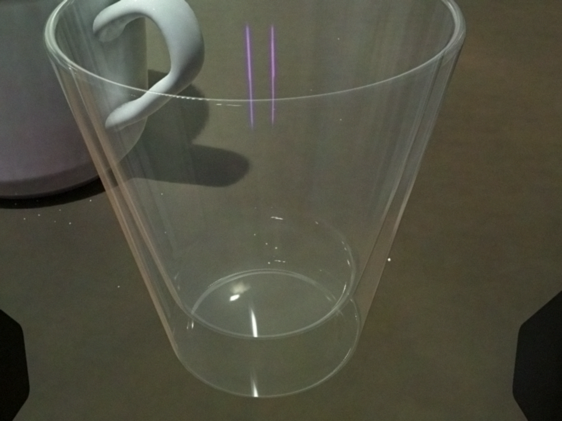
distance from point (546, 175) to point (31, 349) (mm)	173
closer one (point (482, 40), point (425, 273))	point (425, 273)
est. distance point (410, 275) to point (482, 40) (mm)	181
point (410, 275) depth value (mm)	185
nearer of point (403, 318) and point (546, 175)	point (403, 318)
point (31, 349) depth value (mm)	164
point (425, 273)–point (20, 20) distance (mm)	130
point (20, 20) camera depth (mm)	170
